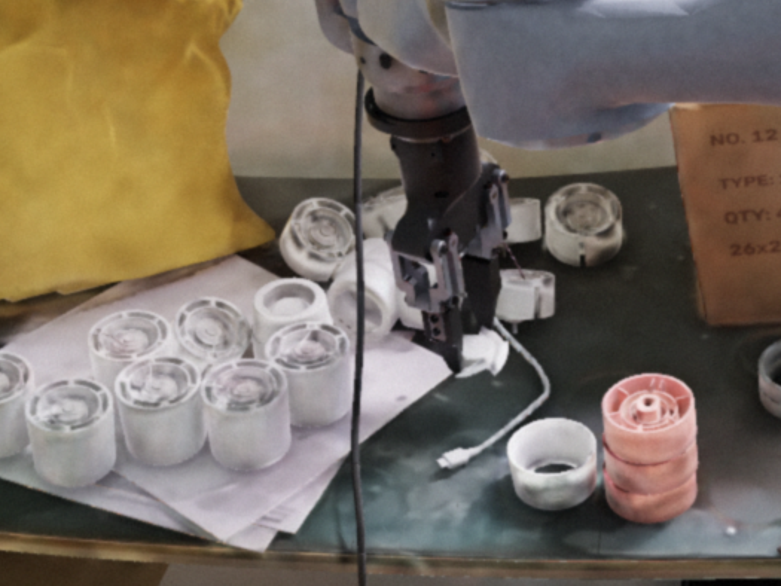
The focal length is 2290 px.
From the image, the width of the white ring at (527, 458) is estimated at 0.05 meters.
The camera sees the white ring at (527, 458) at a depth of 1.42 meters.
